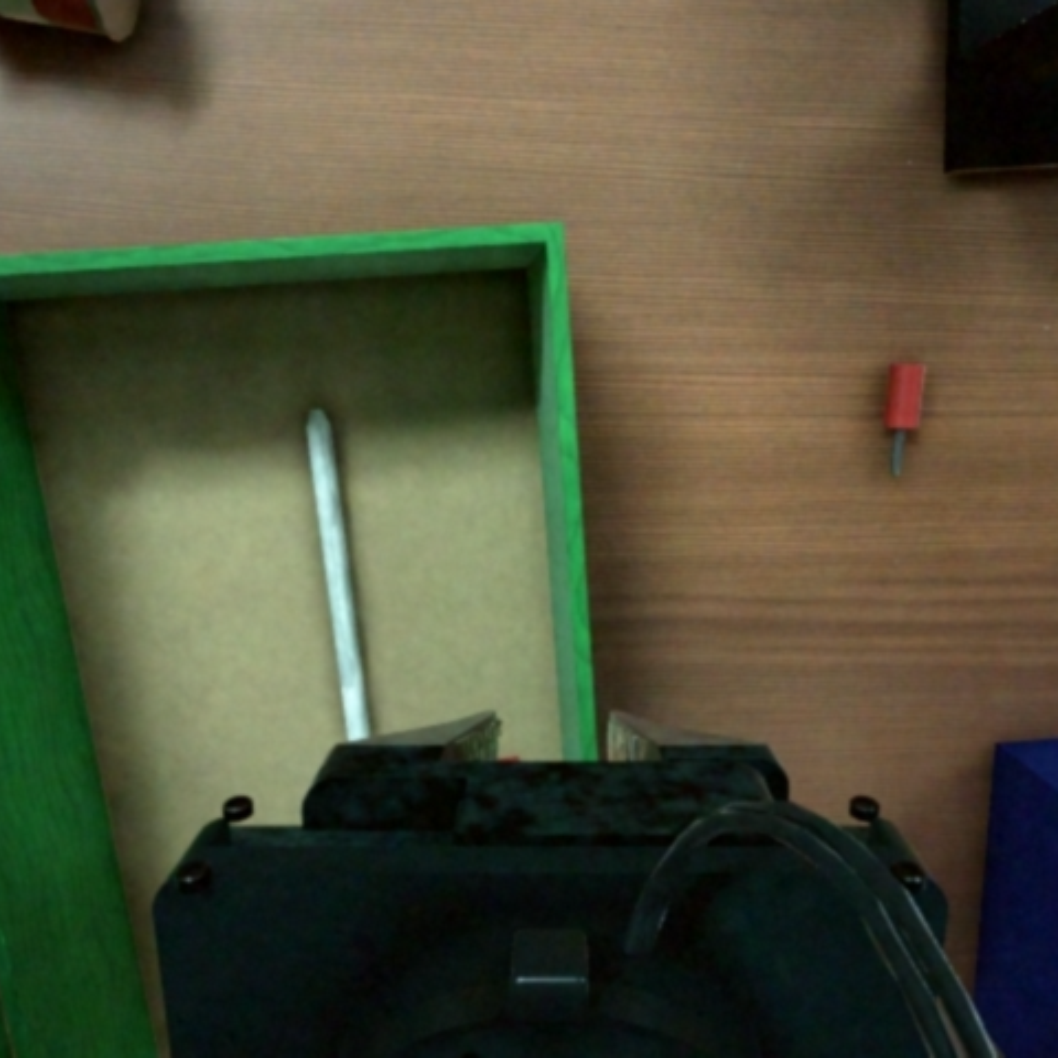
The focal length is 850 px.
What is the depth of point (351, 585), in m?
0.326
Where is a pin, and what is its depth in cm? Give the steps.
Location: (900, 402)
Opposite edges: (894, 477), (907, 363)
Span in the image = √((907 − 894)² + (477 − 363)²) = 115 px
Actual span ≈ 4.4 cm
Depth = focal length × actual span / span in the image = 850 × 4.4 / 115 = 32.5 cm
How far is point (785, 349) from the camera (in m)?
0.328
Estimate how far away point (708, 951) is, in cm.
11.0
